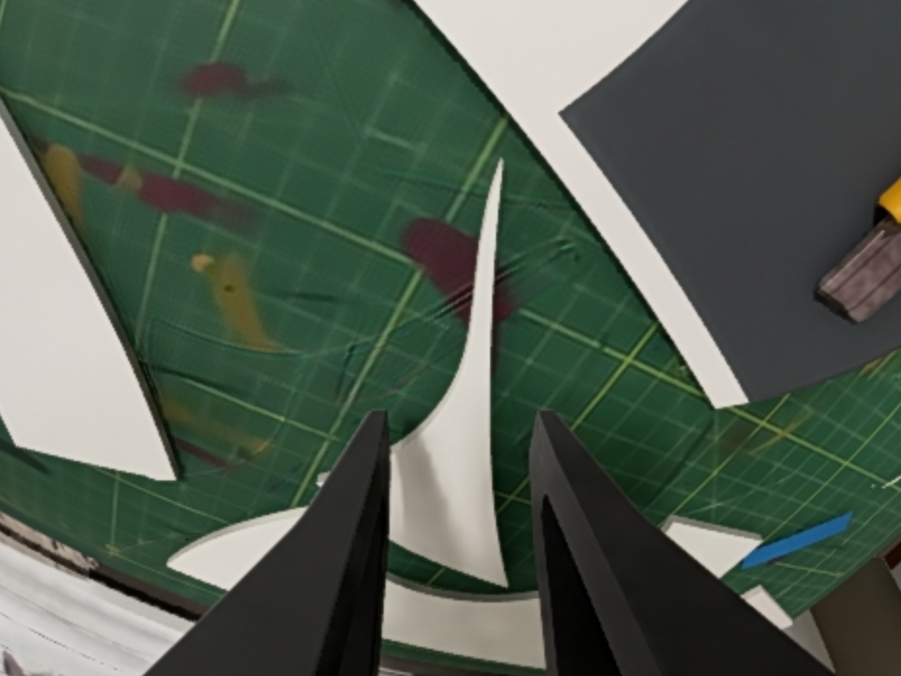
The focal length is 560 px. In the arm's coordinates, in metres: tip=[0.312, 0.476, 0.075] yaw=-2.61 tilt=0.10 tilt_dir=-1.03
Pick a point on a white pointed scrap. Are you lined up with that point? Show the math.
White pointed scrap: pixel (456, 492)
Going straight down, the gripper lands at: (458, 384)
Gap right in the picture ≈ 0.000 m
Gap up in the picture ≈ -0.035 m
Picture right, in the arm's axes = (cos(yaw), sin(yaw)) = (cos(-2.61), sin(-2.61)) = (-0.862, -0.507)
Picture up, in the arm's axes = (-sin(yaw), cos(yaw)) = (0.507, -0.862)
Move = gap right × picture right + gap up × picture up = 0.000 × (-0.862, -0.507) + (-0.035) × (0.507, -0.862) = (-0.018, 0.030) m
New position = tip + move = (0.312, 0.476) + (-0.018, 0.030) = (0.294, 0.506) m
Distance to move = √((-0.018)² + 0.030²) = 0.035 m
Lined up (within 0.02 m)? 0.035 ≥ 0.02, so no
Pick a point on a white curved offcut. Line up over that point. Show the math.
White curved offcut: pixel (64, 324)
Going straight down, the gripper lands at: (458, 384)
Gap right in the picture ≈ -0.089 m
Gap up in the picture ≈ 0.013 m
Picture right, in the arm's axes = (cos(yaw), sin(yaw)) = (cos(-2.61), sin(-2.61)) = (-0.862, -0.507)
Picture up, in the arm's axes = (-sin(yaw), cos(yaw)) = (0.507, -0.862)
Move = gap right × picture right + gap up × picture up = -0.089 × (-0.862, -0.507) + 0.013 × (0.507, -0.862) = (0.083, 0.034) m
New position = tip + move = (0.312, 0.476) + (0.083, 0.034) = (0.395, 0.510) m
Distance to move = √(0.083² + 0.034²) = 0.090 m
Lined up already (within 0.02 m)? 0.090 ≥ 0.02, so no
